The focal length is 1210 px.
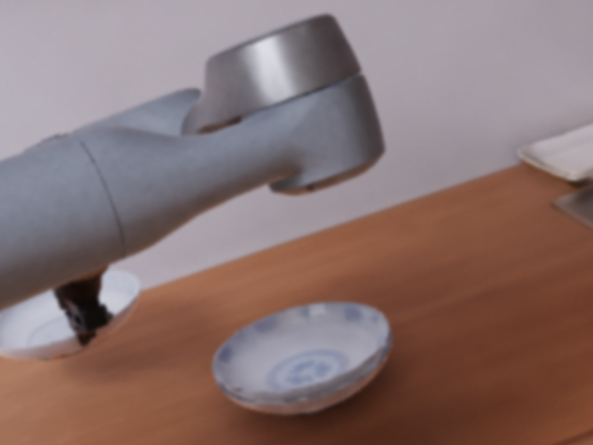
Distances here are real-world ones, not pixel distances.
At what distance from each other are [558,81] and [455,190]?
227 mm

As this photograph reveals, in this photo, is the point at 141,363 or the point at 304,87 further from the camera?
the point at 141,363

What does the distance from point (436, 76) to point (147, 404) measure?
0.673 m

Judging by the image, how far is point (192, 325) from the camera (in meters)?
1.579

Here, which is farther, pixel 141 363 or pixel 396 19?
pixel 396 19

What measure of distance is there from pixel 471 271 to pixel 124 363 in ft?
1.494

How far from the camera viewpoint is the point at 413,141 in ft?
5.848

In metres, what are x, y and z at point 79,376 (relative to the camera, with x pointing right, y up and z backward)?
(-0.273, -0.194, -1.518)

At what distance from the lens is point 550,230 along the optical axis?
158.9 centimetres

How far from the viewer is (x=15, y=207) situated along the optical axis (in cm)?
73.9

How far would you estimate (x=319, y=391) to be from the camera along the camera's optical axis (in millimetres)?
1249

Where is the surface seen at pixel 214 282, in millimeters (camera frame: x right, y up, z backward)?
(-115, -85, -1696)

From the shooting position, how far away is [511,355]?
1.306 m

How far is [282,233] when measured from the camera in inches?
69.53

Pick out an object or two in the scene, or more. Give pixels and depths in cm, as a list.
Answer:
- white plate [299,410]: 126.1 cm

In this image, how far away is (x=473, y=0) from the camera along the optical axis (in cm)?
174.7

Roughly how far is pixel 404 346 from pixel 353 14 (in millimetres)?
540

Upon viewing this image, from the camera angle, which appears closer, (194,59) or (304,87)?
(304,87)
